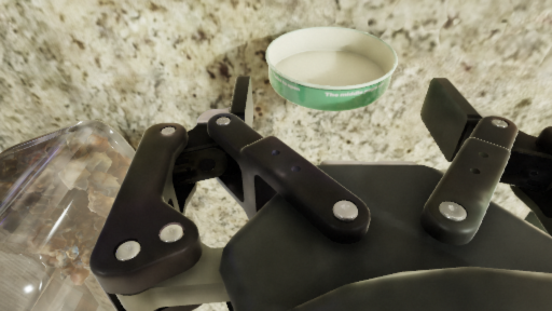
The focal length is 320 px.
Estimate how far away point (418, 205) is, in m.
0.085
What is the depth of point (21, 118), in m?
0.255
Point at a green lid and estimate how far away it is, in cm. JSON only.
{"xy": [311, 59], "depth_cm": 20.9}
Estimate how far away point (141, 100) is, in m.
0.245
